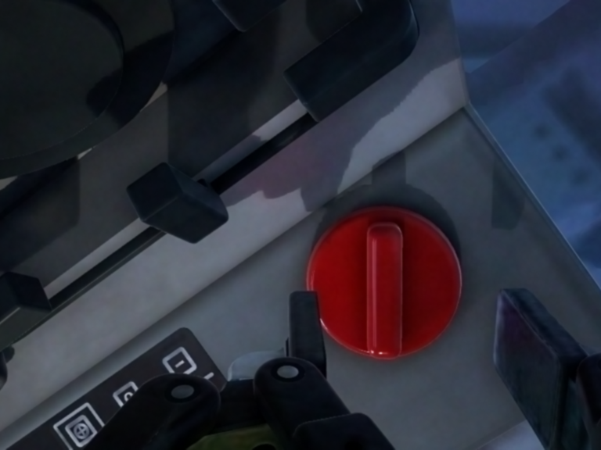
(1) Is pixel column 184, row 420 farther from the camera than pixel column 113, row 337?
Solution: no
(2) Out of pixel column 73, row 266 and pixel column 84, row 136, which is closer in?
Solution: pixel column 84, row 136
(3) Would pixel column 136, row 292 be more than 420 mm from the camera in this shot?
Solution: no
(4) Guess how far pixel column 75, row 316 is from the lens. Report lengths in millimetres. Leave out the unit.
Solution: 170
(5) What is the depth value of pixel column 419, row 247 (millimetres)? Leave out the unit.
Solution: 187
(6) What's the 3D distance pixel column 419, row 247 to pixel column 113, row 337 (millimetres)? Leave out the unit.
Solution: 92
